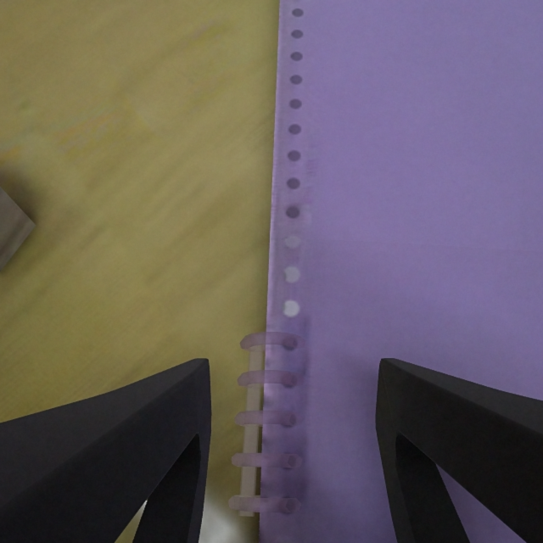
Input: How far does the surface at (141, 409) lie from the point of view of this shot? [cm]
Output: 5.0 cm
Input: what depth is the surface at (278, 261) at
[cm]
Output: 14.1 cm
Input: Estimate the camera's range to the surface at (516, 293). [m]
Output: 0.139 m
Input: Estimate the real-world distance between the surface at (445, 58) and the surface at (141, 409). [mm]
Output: 160 mm
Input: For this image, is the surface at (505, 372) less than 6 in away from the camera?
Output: Yep
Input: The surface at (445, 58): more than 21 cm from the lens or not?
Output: Nope
